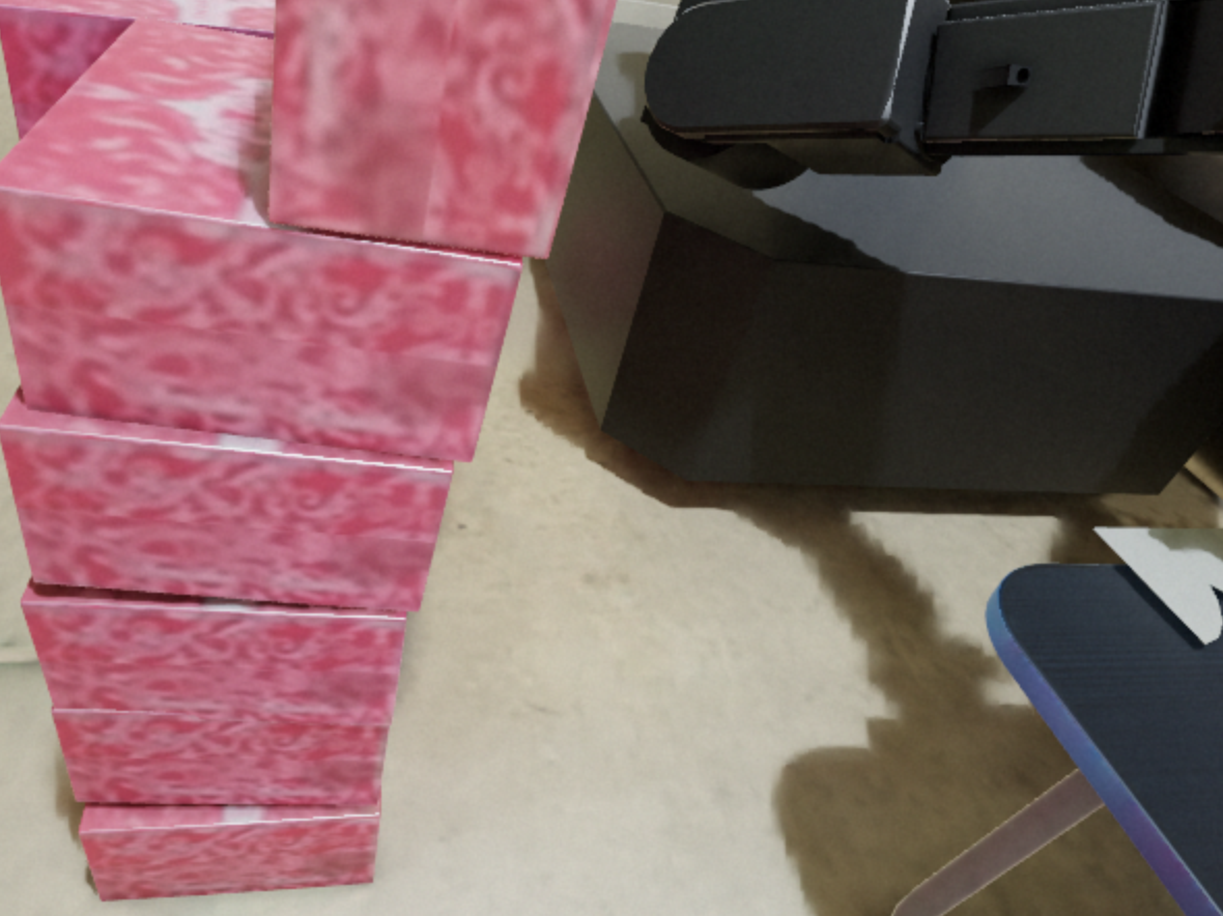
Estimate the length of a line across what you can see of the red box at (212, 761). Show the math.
Physical size ~ 14.0 cm
Endpoints: (62, 753), (383, 772)
Size in pixels = sqrt((383 - 62)**2 + (772 - 753)**2) = 322 px
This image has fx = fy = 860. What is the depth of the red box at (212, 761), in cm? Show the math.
Distance = focal length * physical size / size in pixels = 860 * 14.0 / 322 = 37.4 cm
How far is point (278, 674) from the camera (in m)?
0.35
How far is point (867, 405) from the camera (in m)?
0.69
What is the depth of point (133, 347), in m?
0.25
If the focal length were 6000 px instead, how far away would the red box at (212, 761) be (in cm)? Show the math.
Distance = focal length * physical size / size in pixels = 6000 * 14.0 / 322 = 260.9 cm
